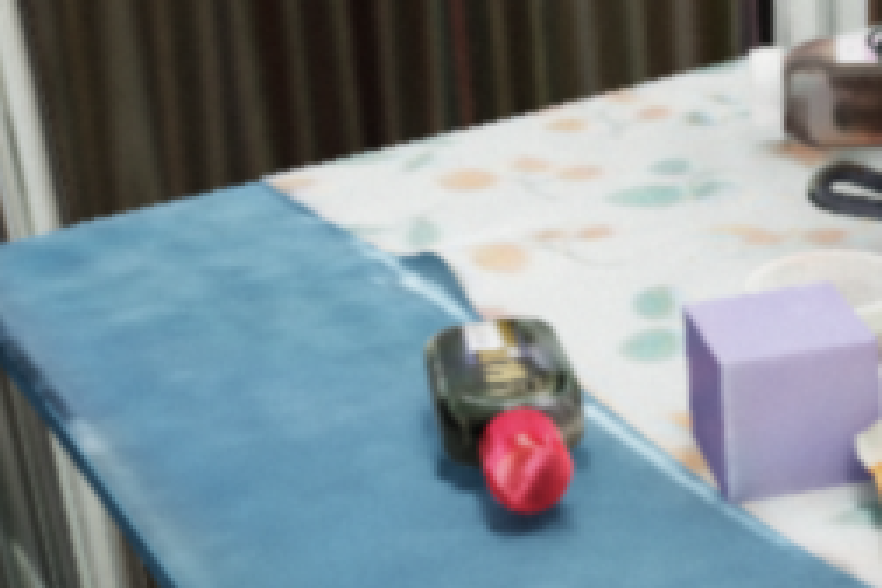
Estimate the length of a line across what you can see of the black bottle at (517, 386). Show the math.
Physical size ≈ 5.0 cm
Opposite edges: (431, 403), (577, 375)
Size in the image = √((577 − 431)² + (403 − 375)²) = 149 px
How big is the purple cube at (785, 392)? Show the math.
Physical size ≈ 6.9 cm
Opposite edges: (768, 290), (802, 492)
Size in the image = √((802 − 768)² + (492 − 290)²) = 205 px
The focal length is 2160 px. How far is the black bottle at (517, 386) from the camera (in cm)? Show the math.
Depth = focal length × physical size ÷ size in the image = 2160 × 5.0 ÷ 149 = 72.5 cm
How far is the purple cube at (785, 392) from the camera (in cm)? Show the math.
Depth = focal length × physical size ÷ size in the image = 2160 × 6.9 ÷ 205 = 72.7 cm
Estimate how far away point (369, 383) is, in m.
0.808
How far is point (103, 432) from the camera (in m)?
0.790
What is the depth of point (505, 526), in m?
0.698
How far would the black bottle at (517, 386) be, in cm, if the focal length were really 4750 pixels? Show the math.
Depth = focal length × physical size ÷ size in the image = 4750 × 5.0 ÷ 149 = 159.4 cm
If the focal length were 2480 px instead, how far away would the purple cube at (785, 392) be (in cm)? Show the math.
Depth = focal length × physical size ÷ size in the image = 2480 × 6.9 ÷ 205 = 83.5 cm
